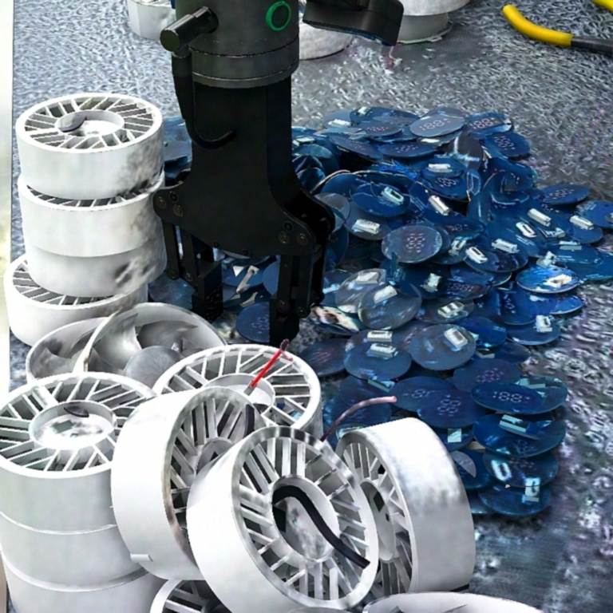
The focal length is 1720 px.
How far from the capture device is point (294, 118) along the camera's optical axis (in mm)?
1136

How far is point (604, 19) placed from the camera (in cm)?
126.0

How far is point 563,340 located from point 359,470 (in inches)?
8.36

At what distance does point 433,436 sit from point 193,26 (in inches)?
8.29

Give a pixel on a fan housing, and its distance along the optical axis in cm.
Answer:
[318,516], 65.2 cm

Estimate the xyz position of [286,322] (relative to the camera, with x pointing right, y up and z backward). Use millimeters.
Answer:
(-10, -8, -866)

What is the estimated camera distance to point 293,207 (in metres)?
0.84

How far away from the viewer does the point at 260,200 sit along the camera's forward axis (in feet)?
2.72

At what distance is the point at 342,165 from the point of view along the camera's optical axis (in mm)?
1022

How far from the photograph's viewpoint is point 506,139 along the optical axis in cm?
107.9

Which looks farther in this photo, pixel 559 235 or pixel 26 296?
pixel 559 235

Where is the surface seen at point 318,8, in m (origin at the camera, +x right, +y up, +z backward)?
(0.006, 0.153, -0.884)

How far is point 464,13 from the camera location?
4.205 feet

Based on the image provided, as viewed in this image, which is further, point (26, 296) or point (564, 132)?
point (564, 132)

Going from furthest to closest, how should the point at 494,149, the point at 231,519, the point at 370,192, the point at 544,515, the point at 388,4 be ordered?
the point at 494,149, the point at 370,192, the point at 388,4, the point at 544,515, the point at 231,519

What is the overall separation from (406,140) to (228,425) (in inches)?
15.40

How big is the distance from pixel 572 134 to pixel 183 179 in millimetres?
322

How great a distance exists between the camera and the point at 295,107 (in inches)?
45.32
